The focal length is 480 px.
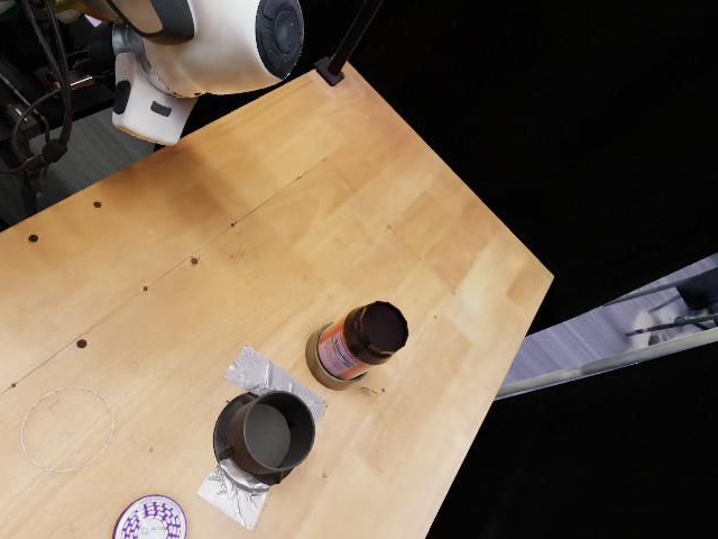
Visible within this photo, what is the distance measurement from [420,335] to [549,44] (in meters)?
0.49

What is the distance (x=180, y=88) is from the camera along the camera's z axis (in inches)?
17.18

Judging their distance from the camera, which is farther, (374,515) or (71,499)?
(374,515)

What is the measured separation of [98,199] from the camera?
1.847ft

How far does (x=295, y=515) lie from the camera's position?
0.53 metres

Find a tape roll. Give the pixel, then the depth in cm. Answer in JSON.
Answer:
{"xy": [311, 349], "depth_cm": 60.0}

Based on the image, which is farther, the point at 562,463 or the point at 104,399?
the point at 562,463

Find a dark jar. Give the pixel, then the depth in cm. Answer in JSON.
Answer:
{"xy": [341, 356], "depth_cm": 55.1}

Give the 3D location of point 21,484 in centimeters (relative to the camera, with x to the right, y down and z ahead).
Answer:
(-30.7, 19.6, 41.9)

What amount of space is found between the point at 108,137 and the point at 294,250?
1.22 metres

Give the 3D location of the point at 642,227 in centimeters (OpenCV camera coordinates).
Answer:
(50.2, -7.5, 87.3)

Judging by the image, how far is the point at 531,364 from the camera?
2.06 m

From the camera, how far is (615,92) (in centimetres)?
75.3

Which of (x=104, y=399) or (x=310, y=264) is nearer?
(x=104, y=399)

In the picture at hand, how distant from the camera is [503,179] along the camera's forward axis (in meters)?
0.94

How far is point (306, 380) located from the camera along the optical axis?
59.8 cm

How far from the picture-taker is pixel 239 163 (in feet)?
2.26

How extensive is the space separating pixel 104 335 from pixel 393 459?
37.8 cm

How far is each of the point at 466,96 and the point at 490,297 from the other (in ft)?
1.20
